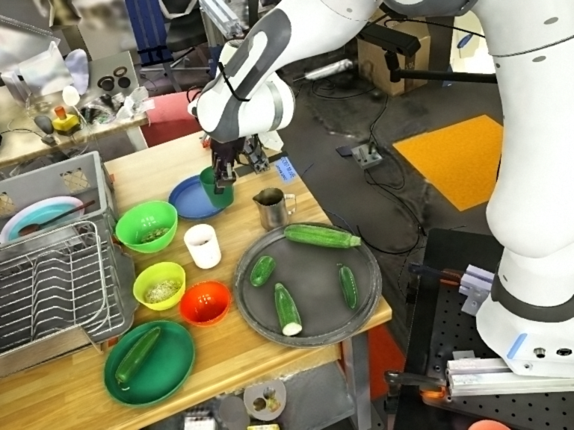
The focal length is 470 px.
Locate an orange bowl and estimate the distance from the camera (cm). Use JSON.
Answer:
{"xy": [196, 308], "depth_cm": 102.8}

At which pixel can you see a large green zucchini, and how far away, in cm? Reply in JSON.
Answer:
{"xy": [329, 240], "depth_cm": 109.1}

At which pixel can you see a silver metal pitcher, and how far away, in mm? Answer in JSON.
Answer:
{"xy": [265, 200], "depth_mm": 1205}

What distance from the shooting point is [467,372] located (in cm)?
80.9

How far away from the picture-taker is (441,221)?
85.25 inches

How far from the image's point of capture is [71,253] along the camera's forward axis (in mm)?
1158

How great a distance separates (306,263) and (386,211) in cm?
125.0

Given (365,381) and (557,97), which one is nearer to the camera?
(557,97)

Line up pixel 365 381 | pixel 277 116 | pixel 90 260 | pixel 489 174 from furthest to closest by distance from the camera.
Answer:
1. pixel 489 174
2. pixel 365 381
3. pixel 90 260
4. pixel 277 116

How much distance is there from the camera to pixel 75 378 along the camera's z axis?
0.958m

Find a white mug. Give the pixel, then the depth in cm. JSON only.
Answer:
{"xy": [204, 257], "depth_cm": 109.7}

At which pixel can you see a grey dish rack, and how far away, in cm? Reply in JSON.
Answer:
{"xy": [33, 247], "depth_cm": 113.1}

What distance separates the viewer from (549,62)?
50.2 cm

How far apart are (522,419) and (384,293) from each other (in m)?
1.146

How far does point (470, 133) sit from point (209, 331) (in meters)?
2.130

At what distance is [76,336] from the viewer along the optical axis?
0.926 meters

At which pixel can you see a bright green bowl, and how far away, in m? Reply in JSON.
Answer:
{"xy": [154, 210], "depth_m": 1.245}

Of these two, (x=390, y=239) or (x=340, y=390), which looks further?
(x=390, y=239)

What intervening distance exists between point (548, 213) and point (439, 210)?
1.742 m

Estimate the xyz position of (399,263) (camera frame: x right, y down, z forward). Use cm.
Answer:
(48.5, 20.8, 202.2)

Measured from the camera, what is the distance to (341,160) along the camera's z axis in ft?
8.514

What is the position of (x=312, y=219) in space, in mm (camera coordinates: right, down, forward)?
(64, 12, 1200)

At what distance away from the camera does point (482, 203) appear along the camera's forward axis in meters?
2.212
